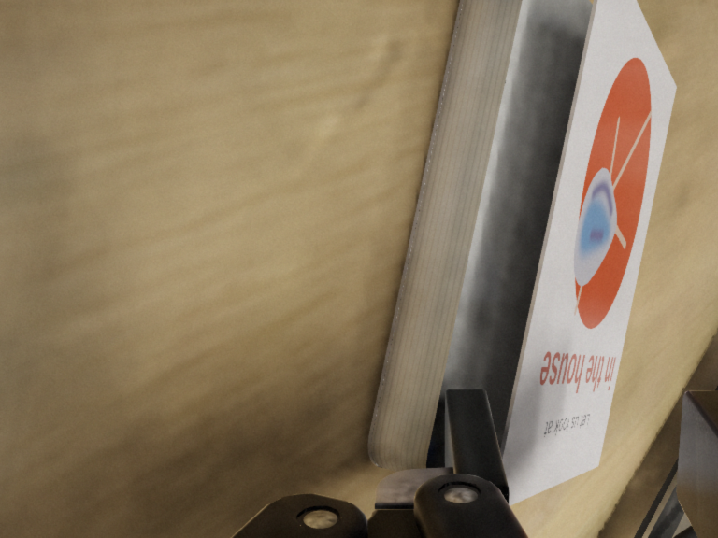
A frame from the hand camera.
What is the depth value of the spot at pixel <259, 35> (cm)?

around 13.6 cm

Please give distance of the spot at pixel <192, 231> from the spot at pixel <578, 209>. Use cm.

around 7.7 cm

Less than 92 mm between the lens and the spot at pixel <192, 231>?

no

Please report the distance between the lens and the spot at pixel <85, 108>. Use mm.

around 115 mm

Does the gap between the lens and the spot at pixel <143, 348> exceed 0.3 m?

no

